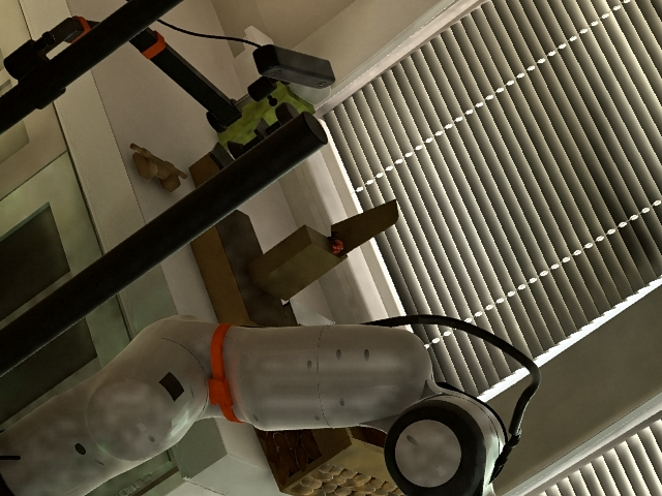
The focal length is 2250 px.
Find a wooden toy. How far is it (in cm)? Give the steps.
Location: (166, 173)
Endpoints: (132, 156), (180, 183)
Span in pixels = √((180 − 132)² + (183 − 156)²) = 55 px
Physical span ≈ 7.9 cm
Depth = focal length × physical span / span in pixels = 2250 × 7.9 / 55 = 323.2 cm
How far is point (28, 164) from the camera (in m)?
3.164
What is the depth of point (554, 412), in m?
3.049
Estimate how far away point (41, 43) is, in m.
2.495
